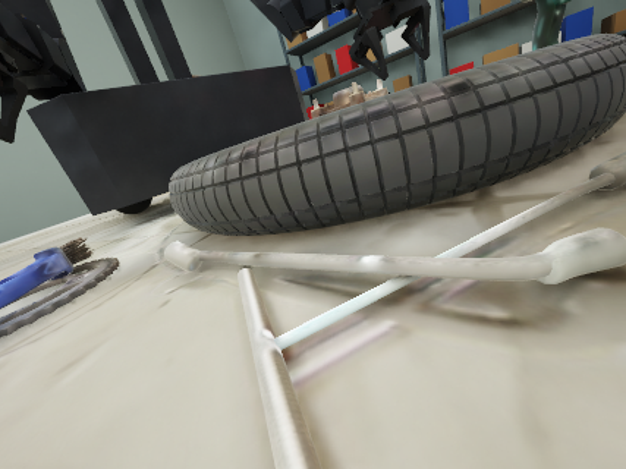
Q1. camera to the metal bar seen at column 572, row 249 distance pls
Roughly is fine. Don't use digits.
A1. nine centimetres

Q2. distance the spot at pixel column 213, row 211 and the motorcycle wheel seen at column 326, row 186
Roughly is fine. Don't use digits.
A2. eleven centimetres

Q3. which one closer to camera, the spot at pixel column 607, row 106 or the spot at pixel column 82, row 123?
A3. the spot at pixel column 607, row 106

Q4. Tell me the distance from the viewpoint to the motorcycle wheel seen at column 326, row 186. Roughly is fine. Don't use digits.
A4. seventeen centimetres

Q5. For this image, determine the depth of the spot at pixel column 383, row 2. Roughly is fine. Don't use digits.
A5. forty-three centimetres

